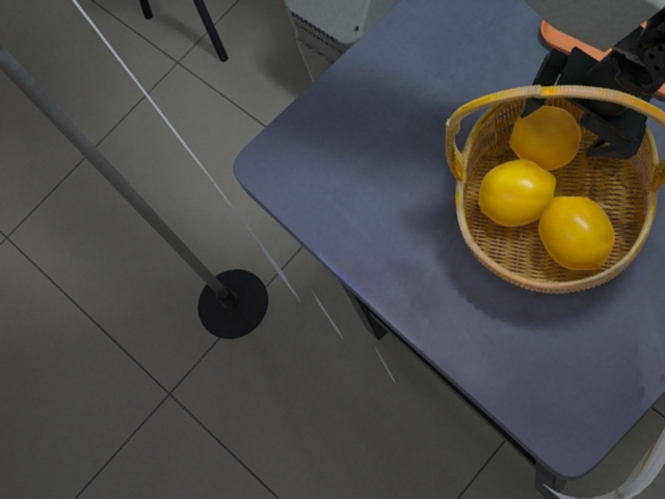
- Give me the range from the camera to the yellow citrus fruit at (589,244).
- approximately 3.2 feet
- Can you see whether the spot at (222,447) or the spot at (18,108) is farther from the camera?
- the spot at (18,108)
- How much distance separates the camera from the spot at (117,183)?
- approximately 4.5 feet
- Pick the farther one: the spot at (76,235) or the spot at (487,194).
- the spot at (76,235)
